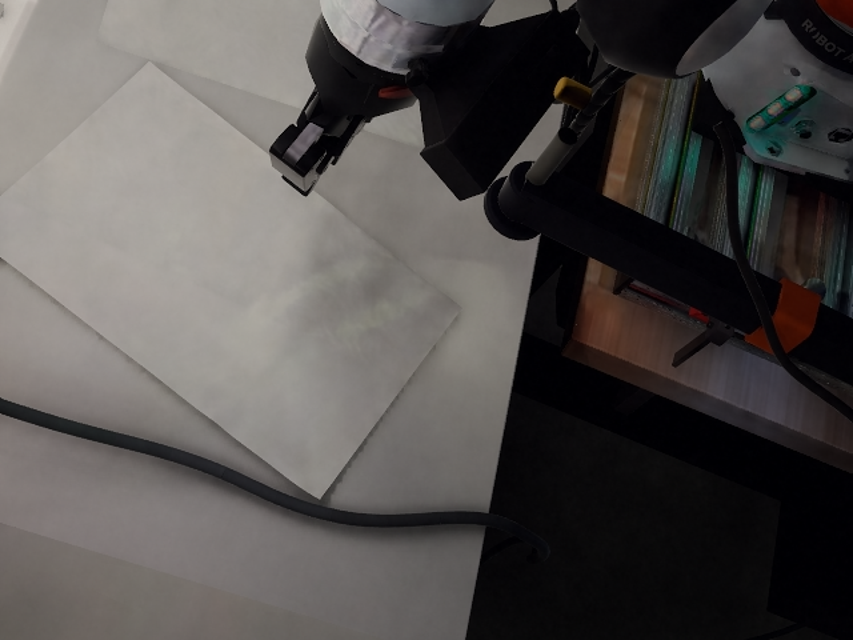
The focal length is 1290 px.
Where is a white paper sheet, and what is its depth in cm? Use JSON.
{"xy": [329, 336], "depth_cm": 87.0}
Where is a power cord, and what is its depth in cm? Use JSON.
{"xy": [327, 514], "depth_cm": 80.6}
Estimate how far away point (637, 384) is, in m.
1.105
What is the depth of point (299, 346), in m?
0.859
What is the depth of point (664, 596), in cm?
186.5
